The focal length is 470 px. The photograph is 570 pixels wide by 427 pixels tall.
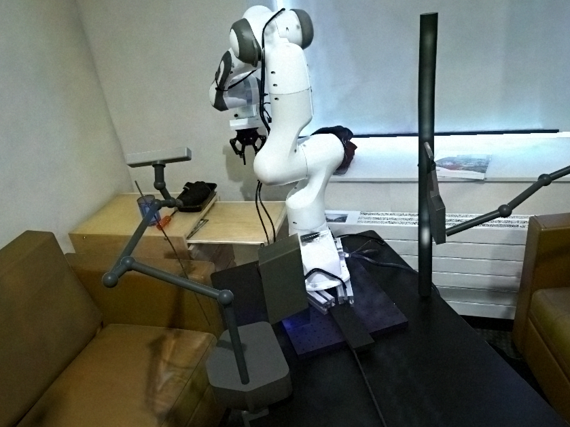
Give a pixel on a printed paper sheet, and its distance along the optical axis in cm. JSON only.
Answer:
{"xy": [479, 162], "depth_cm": 197.7}

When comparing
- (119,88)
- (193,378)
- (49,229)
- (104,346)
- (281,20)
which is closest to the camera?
(281,20)

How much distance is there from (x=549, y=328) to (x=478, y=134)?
92.4 centimetres

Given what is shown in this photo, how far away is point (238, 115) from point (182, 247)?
58.1 centimetres

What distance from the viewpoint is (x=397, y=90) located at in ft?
7.174

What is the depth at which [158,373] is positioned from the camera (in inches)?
61.69

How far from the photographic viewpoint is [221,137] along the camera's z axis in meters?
2.124

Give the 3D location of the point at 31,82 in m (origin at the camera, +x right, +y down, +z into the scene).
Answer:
(-0.986, -0.510, 1.793)

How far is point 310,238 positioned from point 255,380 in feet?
1.460

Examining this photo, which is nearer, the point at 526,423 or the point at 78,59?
the point at 526,423

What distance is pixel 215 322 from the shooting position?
5.710ft

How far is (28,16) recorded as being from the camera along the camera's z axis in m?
1.777

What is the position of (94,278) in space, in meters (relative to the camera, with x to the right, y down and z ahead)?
(-0.752, 0.257, 1.811)

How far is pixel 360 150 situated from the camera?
2.286 meters

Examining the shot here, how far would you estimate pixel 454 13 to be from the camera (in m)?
1.972

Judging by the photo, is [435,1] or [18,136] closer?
[18,136]

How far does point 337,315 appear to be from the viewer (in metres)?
1.254

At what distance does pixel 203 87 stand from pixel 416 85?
95.6 centimetres
